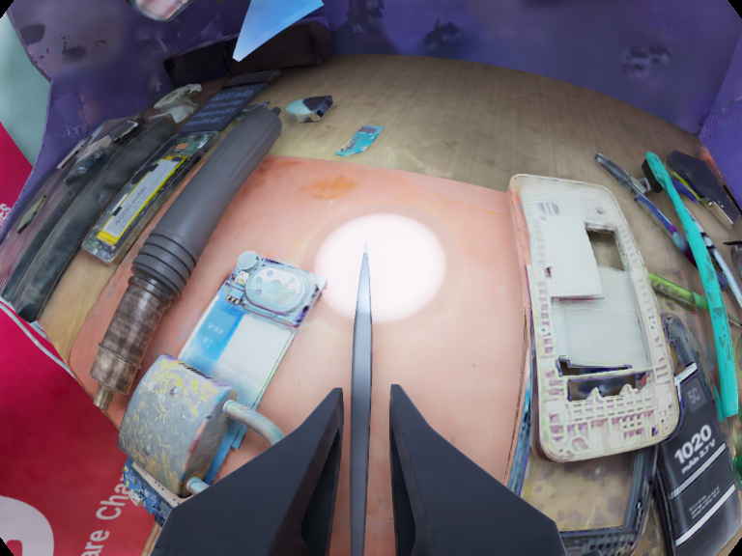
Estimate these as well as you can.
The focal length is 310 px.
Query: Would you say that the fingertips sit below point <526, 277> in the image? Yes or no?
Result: Yes
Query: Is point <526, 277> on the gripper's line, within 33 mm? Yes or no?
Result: No
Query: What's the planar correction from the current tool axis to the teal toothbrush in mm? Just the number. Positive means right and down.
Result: (+192, -88)
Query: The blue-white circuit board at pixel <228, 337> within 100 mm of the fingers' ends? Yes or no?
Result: Yes
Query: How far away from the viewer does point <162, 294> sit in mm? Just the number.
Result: 129
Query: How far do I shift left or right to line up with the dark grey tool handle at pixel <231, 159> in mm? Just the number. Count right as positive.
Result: -84
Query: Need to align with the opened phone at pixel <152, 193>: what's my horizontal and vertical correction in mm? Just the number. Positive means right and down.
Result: (-173, -69)
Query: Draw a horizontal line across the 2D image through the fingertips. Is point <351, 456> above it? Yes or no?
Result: No
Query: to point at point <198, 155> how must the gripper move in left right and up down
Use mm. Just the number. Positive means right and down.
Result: (-147, -94)
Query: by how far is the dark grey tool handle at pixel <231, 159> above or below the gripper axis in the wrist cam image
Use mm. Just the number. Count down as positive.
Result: -85
